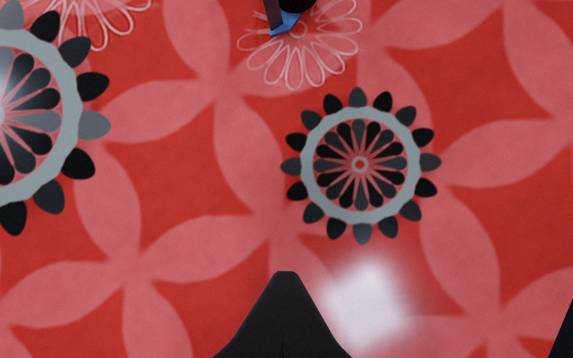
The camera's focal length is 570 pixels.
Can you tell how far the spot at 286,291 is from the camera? Roughly 9.9 cm.
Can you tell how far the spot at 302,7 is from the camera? Roughly 24.1 cm.
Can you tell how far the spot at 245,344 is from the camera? Roughly 7.8 cm.
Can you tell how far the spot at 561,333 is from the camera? Roughly 72.4 cm.
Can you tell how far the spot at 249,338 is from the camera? Roughly 8.0 cm.
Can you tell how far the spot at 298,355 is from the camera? Roughly 7.5 cm.
